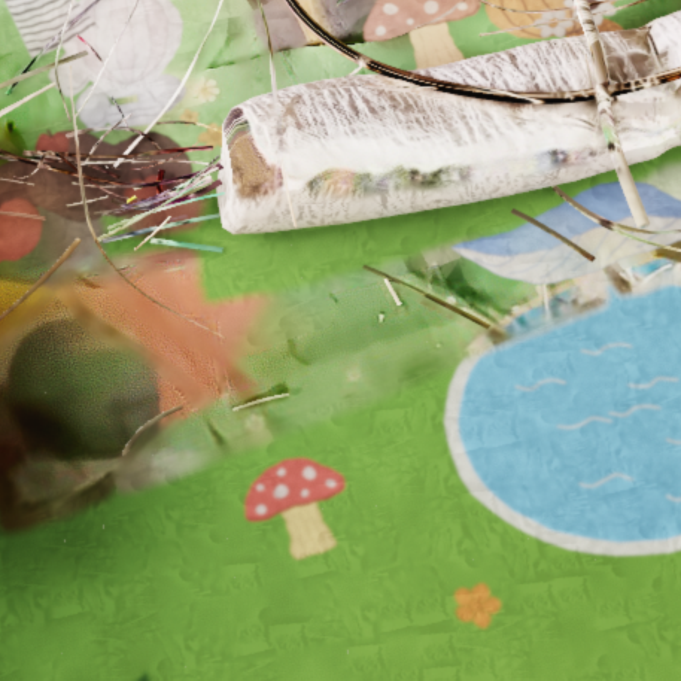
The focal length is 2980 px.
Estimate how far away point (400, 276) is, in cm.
266.3
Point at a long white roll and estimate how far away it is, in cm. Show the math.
Position in the image: (407, 152)
Edge pixels: (399, 79), (420, 211)
Apparent size = sqrt((420 - 399)**2 + (211 - 79)**2) = 134 px
Actual size ~ 12.3 cm
Distance from the camera = focal length * actual size / apparent size = 2980 * 12.3 / 134 = 273.5 cm
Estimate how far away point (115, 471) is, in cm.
257.3
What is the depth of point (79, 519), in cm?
255.1
